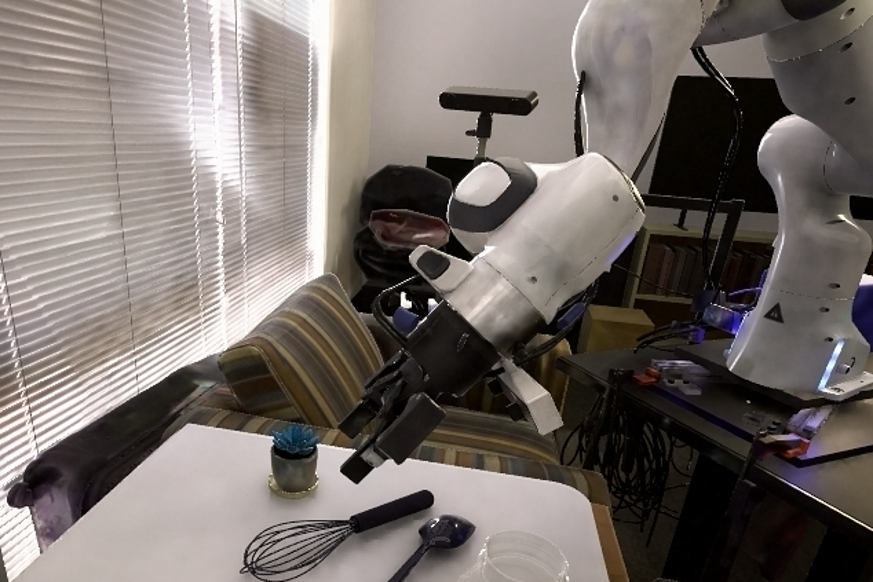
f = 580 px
grip width for the blue succulent: 5.7 centimeters
the blue succulent actual length: 8.4 centimeters
measured distance the black whisk @ (383, 515) to the blue succulent @ (296, 450): 13.6 centimeters
